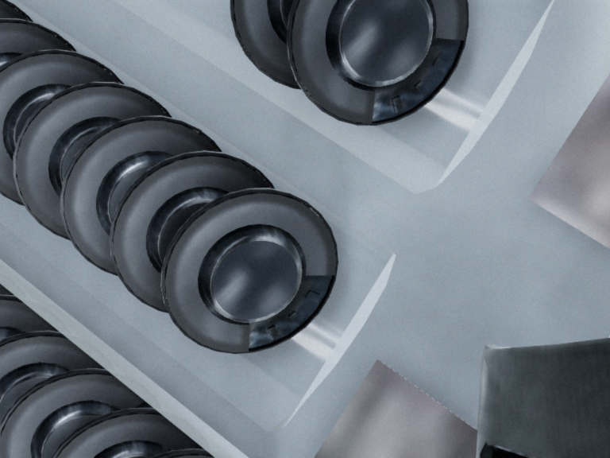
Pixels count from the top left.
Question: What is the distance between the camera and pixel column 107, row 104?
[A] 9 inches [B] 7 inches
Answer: B

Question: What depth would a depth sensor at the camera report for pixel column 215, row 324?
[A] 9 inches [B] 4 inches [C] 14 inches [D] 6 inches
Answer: D

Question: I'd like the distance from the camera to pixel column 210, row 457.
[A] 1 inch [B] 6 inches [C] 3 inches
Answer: B

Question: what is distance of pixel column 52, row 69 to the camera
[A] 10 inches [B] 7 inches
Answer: B

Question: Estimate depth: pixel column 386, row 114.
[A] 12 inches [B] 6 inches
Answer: B

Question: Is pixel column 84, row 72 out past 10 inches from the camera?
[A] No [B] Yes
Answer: A

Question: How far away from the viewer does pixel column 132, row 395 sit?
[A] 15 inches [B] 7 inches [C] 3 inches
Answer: B

